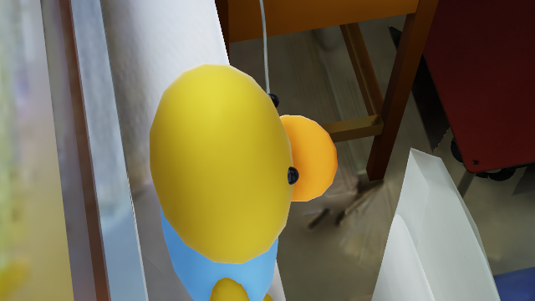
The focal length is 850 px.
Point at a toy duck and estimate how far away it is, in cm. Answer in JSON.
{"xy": [241, 176], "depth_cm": 44.4}
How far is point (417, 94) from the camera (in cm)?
174.8
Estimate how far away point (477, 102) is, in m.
1.581
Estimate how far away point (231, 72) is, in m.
0.479
